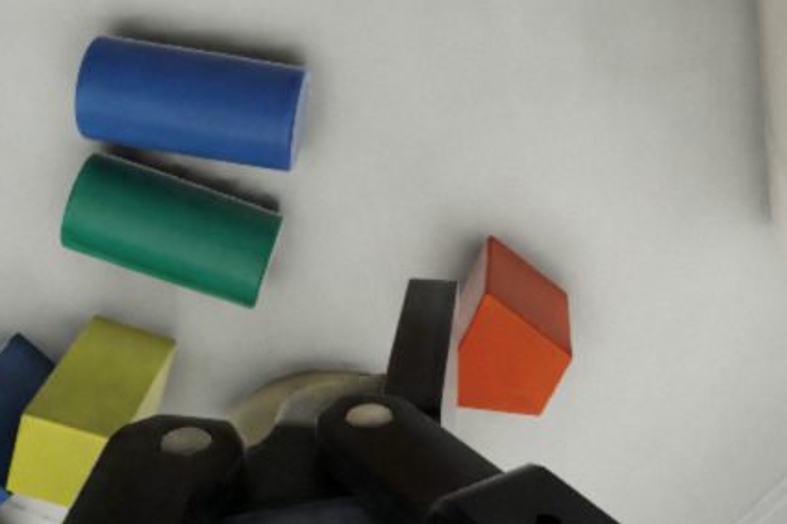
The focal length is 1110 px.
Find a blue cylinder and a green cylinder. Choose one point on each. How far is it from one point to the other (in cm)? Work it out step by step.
Blue cylinder: at (206, 106), depth ≈ 30.9 cm
Green cylinder: at (215, 265), depth ≈ 32.9 cm
Difference across the image ≈ 4.4 cm
Depth difference = 32.9 - 30.9 = 2.0 cm
Total distance = sqrt(difference across the image^2 + depth difference^2) = sqrt(4.4^2 + 2.0^2) = 4.8 cm
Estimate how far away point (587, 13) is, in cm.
32.2
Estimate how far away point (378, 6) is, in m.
0.324
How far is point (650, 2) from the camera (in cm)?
32.0
